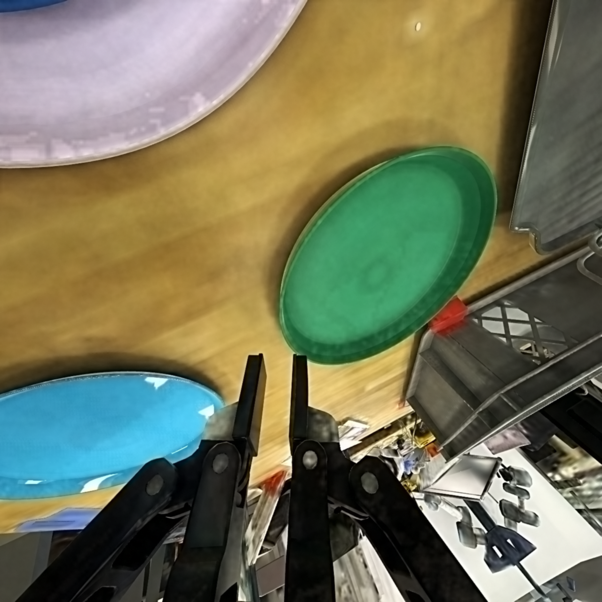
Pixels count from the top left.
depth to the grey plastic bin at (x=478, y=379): 24 centimetres
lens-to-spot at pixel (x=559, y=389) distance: 19 centimetres
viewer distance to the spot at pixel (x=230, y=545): 6 centimetres
